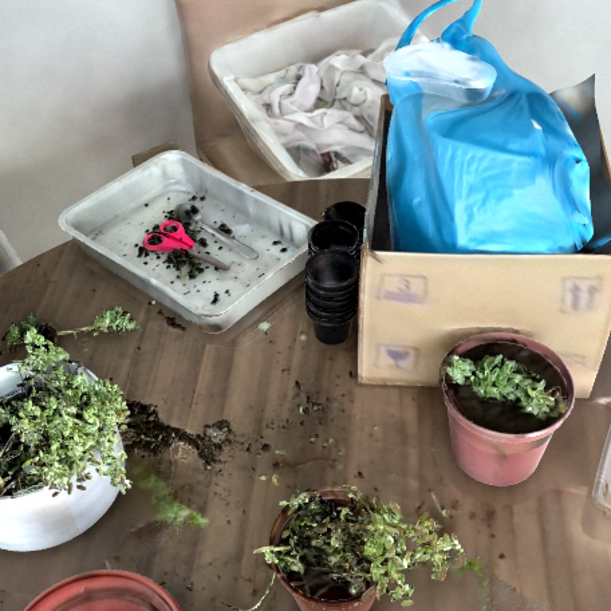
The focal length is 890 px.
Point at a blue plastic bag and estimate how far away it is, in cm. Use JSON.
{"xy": [449, 137], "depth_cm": 87.2}
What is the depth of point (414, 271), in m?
0.869
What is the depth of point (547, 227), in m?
0.859
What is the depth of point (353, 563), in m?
0.758
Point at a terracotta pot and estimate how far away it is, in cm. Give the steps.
Pixel: (314, 562)
Edge pixels: (268, 546), (462, 551)
Apparent size = sqrt((462 - 268)^2 + (551 - 546)^2) = 194 px
True size: about 16.5 cm
Depth = focal length * true size / apparent size = 890 * 16.5 / 194 = 75.7 cm
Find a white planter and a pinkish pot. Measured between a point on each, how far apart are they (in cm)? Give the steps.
White planter: at (54, 456), depth: about 80.3 cm
Pinkish pot: at (521, 390), depth: about 84.4 cm
Gap across the image: about 43.7 cm
Depth gap = 84.4 - 80.3 = 4.1 cm
Straight-line distance = sqrt(gap across the image^2 + depth gap^2) = sqrt(43.7^2 + 4.1^2) = 43.9 cm
